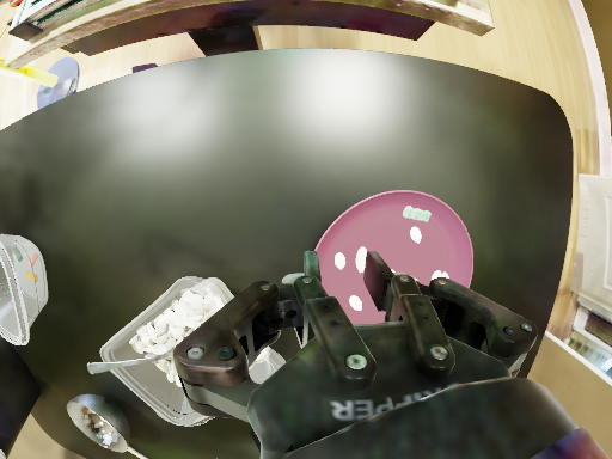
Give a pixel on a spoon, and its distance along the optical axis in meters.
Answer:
[97,368], 0.205 meters

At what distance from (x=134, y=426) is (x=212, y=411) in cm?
47.1

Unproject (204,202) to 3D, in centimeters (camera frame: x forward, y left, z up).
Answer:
(25.5, 10.0, 2.7)

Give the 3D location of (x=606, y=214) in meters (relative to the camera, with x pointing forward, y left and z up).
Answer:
(0.809, -1.636, 0.081)

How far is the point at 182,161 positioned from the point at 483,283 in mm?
378

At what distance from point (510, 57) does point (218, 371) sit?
1555 millimetres

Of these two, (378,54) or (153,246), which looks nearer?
(378,54)

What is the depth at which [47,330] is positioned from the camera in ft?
0.92

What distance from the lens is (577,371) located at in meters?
0.55

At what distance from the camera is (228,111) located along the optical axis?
238mm

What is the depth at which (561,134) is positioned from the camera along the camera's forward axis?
0.830 ft

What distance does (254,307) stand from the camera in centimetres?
9.9

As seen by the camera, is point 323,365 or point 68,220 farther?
point 68,220

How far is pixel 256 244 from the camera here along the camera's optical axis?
10.45 inches

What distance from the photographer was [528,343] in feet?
0.23

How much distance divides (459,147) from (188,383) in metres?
0.31

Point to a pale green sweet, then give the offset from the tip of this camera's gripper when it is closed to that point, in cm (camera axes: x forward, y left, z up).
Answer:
[426,214], offset (8.7, -10.0, 3.8)

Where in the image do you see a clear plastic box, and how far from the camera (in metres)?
[215,299], 0.204 metres

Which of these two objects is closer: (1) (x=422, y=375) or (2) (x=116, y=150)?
(1) (x=422, y=375)

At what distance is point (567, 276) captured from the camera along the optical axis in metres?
1.11
